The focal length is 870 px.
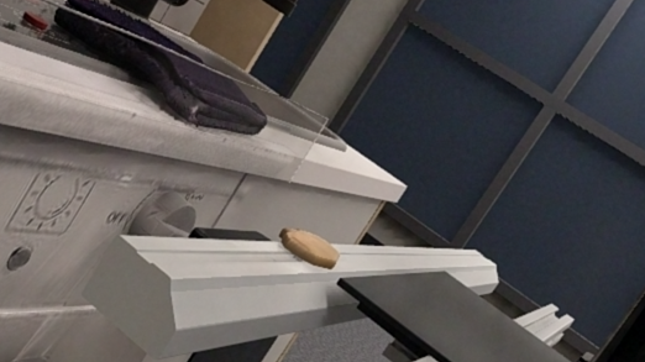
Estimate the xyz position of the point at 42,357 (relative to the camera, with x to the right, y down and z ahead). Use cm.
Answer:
(-15.0, 9.5, 46.6)

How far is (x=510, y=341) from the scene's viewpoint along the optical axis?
39.4 centimetres

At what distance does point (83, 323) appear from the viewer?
1.582 ft

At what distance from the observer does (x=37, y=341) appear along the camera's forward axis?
455 mm

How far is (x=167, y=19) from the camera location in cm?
85.9

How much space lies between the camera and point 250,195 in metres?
0.571

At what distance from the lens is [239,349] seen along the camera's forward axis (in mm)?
719

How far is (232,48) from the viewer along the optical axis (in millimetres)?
883

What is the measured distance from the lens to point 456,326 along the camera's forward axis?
0.355 m

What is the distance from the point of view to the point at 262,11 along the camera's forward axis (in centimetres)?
87.4
